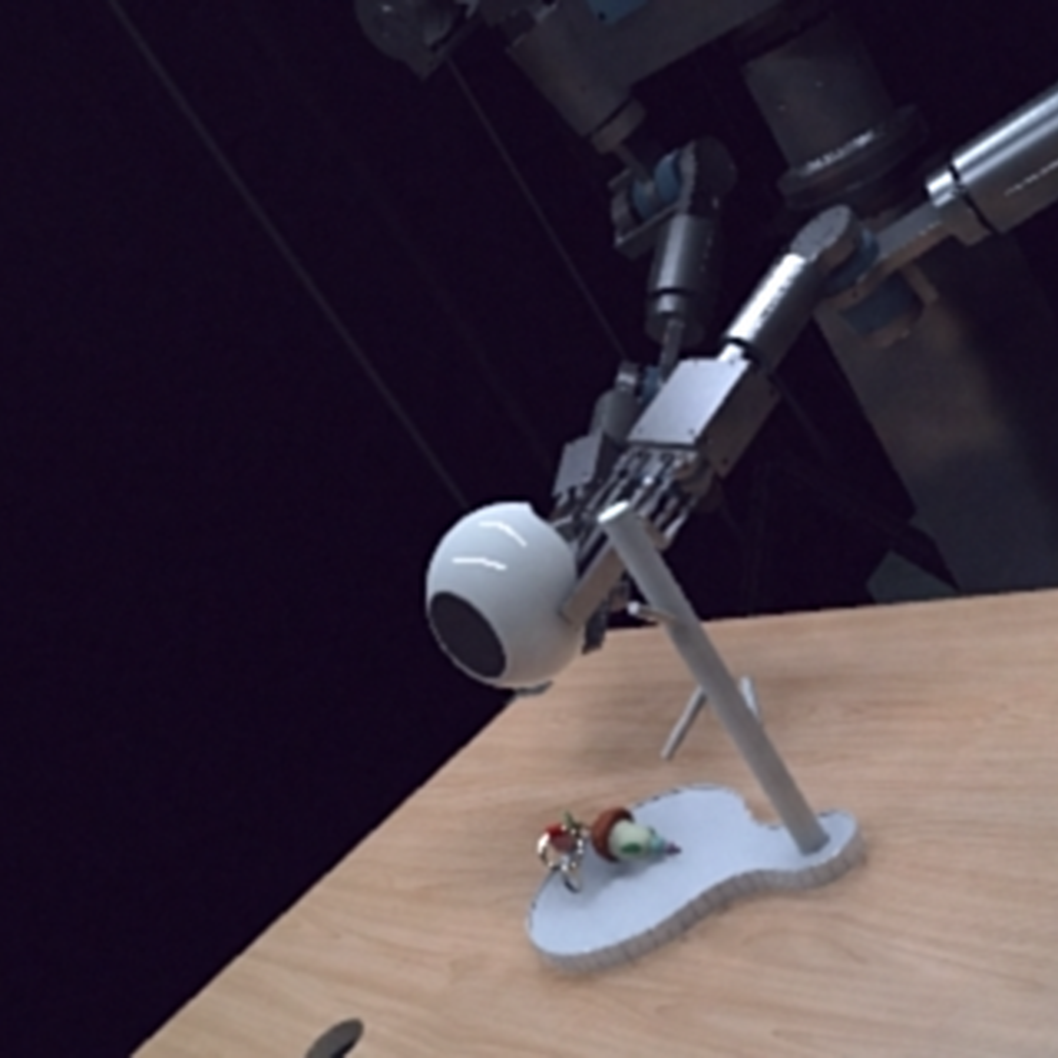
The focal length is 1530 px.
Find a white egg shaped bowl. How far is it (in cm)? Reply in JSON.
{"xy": [487, 586], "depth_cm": 107.6}
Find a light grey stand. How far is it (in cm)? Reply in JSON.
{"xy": [639, 920], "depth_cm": 96.3}
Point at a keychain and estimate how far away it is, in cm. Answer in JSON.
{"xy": [623, 834], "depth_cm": 102.5}
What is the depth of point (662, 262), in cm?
154.5
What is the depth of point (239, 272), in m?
2.320
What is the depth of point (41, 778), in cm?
214.7
